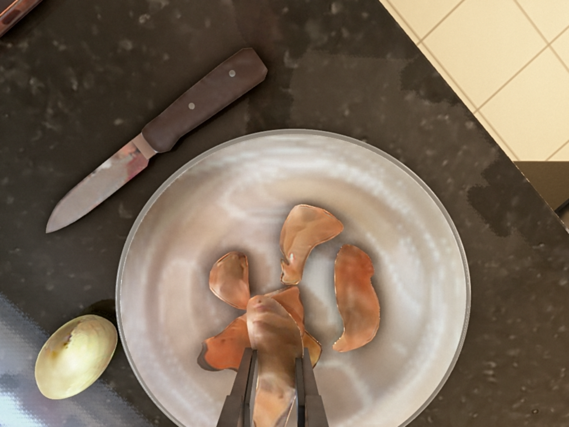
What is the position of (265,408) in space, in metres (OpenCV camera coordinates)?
(-0.010, 0.106, 0.178)

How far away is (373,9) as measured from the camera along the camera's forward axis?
21.0 cm

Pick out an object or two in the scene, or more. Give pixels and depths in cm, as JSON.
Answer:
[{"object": "silver bladed kitchen knife", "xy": [93, 188], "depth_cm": 22.1}, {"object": "onion skin", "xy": [297, 242], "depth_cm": 21.2}]

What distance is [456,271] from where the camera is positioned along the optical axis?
0.672 feet

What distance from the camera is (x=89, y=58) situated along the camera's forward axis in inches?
8.37

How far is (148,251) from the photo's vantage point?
202 mm

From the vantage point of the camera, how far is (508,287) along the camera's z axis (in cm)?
24.1

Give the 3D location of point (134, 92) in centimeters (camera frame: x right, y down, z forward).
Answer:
(-9.9, -7.9, 21.6)

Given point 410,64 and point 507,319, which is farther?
point 507,319

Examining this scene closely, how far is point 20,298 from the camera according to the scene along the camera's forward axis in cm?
23.8

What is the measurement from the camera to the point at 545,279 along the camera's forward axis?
0.240 metres

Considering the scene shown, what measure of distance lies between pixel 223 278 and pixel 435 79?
191mm

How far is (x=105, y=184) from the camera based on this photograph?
220 mm

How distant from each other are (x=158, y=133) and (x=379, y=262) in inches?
6.62

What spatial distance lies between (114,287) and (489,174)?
10.86 inches

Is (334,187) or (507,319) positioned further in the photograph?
(507,319)

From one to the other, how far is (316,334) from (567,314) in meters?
0.187

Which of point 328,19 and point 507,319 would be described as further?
point 507,319
